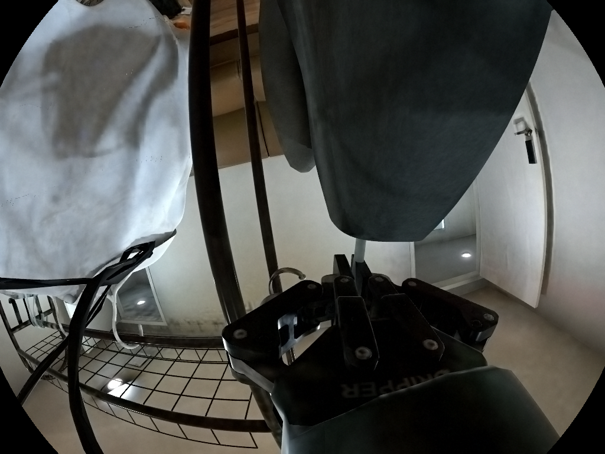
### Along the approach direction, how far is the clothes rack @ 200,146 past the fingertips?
7 millimeters from the fingertips.

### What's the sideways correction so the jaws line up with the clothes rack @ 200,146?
Best guess: 107 millimeters to the left.

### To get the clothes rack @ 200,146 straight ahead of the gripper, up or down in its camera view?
Head up to aim at the clothes rack @ 200,146.

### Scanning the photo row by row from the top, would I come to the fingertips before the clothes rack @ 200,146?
No.

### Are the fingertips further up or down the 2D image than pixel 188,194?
In the 2D image, the fingertips appear further down.

